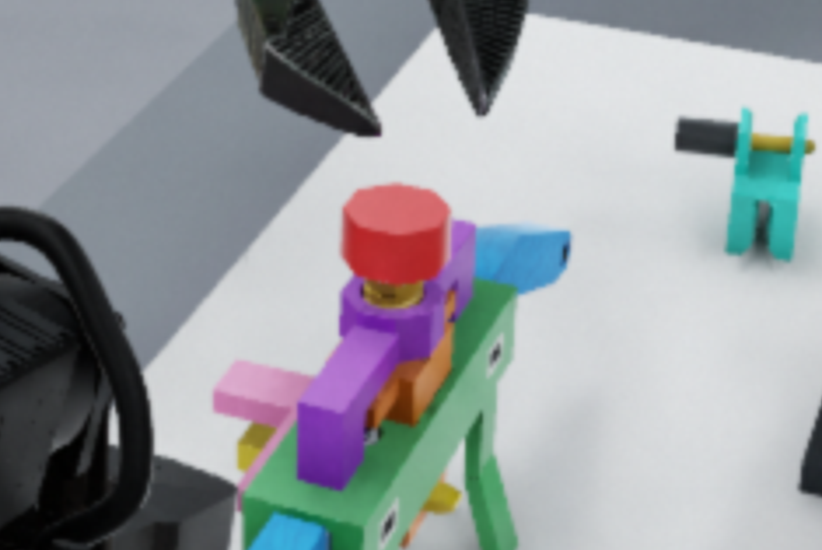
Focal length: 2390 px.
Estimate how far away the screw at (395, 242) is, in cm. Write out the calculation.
True size: about 4.2 cm
Endpoints: (395, 183), (395, 308)
Size in pixels = 308 - 183 = 125 px
Distance from the camera = focal length * true size / size in pixels = 2390 * 4.2 / 125 = 80.3 cm
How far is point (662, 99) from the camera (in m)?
1.24
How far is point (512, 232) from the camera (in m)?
0.93
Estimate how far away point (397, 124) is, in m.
1.22
